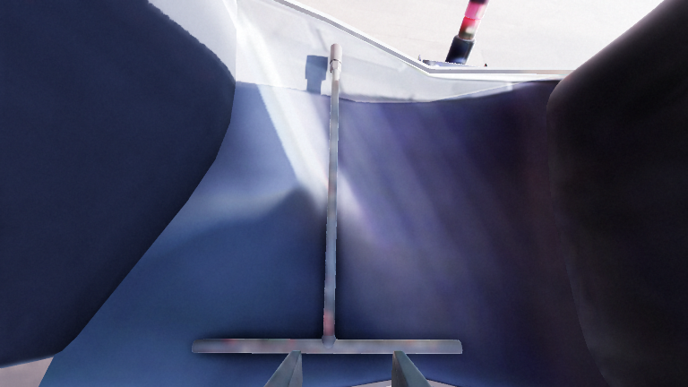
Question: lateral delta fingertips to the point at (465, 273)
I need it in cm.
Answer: Right 10.3 cm.

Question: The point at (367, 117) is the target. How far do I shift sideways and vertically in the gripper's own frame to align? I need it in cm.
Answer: Right 2.4 cm, then up 8.6 cm.

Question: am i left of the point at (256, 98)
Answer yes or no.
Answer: No.

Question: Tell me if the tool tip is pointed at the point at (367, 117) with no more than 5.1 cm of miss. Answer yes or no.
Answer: No.

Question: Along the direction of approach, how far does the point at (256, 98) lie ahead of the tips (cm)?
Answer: 19.4 cm.

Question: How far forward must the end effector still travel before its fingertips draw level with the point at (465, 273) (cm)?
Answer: 12.8 cm.

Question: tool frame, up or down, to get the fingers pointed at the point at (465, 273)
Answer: Down.

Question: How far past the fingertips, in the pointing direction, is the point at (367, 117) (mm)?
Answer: 214 mm.

